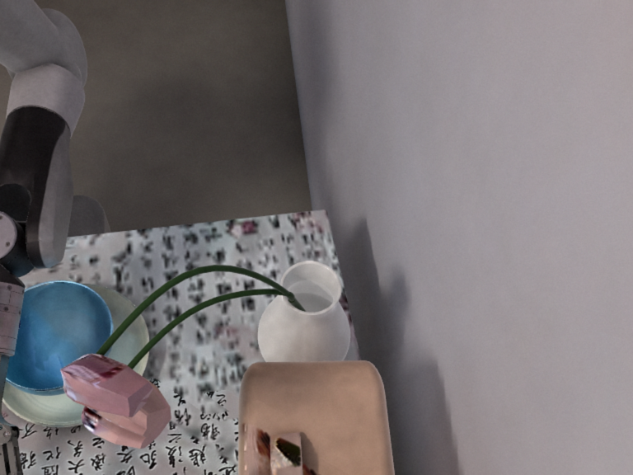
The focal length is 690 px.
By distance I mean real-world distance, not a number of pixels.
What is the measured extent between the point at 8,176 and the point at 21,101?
13.2cm

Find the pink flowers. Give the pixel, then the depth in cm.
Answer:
(112, 402), 47.5 cm

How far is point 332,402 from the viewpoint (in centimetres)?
66.9

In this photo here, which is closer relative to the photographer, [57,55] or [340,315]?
[340,315]

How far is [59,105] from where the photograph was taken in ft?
2.876

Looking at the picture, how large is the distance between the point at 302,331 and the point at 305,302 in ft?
0.436

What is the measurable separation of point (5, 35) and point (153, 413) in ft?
1.664

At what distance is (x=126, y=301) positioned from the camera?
0.947 metres

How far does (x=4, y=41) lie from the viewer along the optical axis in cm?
81.4

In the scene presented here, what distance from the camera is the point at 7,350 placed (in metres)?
0.724

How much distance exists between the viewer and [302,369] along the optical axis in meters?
0.692

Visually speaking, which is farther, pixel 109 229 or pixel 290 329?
pixel 109 229

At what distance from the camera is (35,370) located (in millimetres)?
895

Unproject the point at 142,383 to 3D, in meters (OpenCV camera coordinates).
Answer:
(-0.121, 0.101, 0.479)

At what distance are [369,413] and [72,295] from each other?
1.518ft

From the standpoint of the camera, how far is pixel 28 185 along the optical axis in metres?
0.776

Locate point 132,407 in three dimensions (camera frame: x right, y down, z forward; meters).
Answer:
(-0.127, 0.117, 0.476)

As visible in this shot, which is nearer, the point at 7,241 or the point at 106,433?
the point at 106,433
